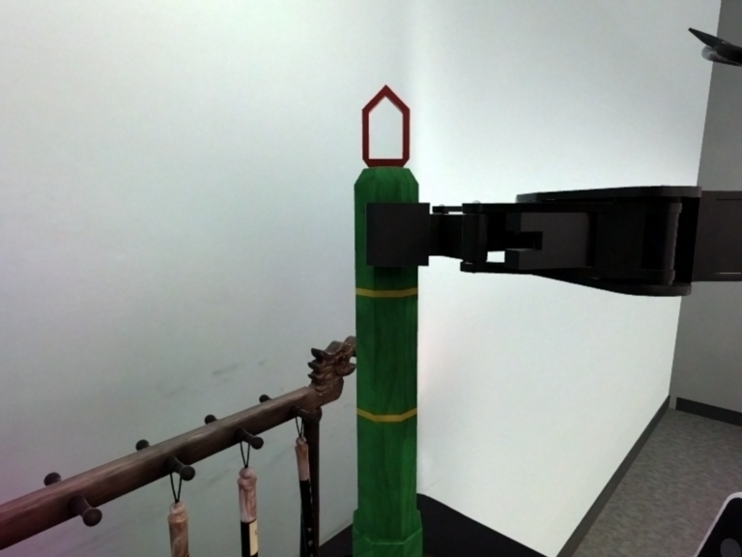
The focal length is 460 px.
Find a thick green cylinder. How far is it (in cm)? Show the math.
Position in the image: (385, 341)
Endpoints: (355, 320), (418, 320)
Size in pixels = 418 - 355 = 63 px
Actual size ≈ 2.0 cm
Depth = focal length · actual size / size in pixels = 460 · 2.0 / 63 = 14.6 cm
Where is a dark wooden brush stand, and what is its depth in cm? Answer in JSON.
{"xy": [85, 484], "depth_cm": 19.8}
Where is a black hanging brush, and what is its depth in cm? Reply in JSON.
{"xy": [249, 526], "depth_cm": 25.5}
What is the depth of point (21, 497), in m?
0.19
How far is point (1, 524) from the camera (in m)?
0.17
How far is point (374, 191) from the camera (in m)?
0.14
